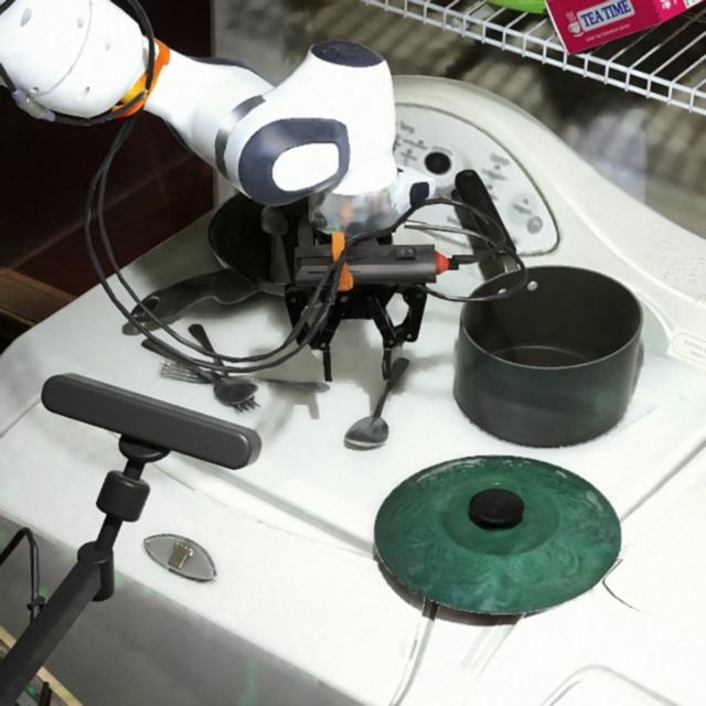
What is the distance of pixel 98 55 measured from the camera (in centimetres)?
226.3

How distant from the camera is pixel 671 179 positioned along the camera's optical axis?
317.5 cm

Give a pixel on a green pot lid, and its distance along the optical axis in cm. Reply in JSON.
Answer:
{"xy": [442, 538], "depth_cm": 254.7}

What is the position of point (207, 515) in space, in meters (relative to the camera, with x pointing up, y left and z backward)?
(-0.164, 0.146, -2.668)

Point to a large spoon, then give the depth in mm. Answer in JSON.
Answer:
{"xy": [365, 426], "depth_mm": 2727}

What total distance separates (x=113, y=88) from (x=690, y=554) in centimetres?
72.9

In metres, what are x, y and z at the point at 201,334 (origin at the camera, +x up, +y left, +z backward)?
(0.020, 0.164, -2.855)

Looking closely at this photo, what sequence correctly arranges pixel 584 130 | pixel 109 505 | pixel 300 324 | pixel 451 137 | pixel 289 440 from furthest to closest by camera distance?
pixel 584 130, pixel 451 137, pixel 289 440, pixel 300 324, pixel 109 505

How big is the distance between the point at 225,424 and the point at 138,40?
17.70 inches

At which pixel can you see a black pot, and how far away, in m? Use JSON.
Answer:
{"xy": [538, 389], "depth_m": 2.651}

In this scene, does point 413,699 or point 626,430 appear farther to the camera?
point 626,430

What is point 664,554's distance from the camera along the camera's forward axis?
2551mm

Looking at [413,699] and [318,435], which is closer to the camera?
[413,699]

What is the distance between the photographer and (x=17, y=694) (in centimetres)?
192.7

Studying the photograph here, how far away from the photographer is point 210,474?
270.6 centimetres

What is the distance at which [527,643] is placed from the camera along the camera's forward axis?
2.48 metres

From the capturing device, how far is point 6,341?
161.68 inches

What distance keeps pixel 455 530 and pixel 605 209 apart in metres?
0.50

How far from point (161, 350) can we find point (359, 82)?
1.683 ft

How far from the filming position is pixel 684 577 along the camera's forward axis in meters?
2.52
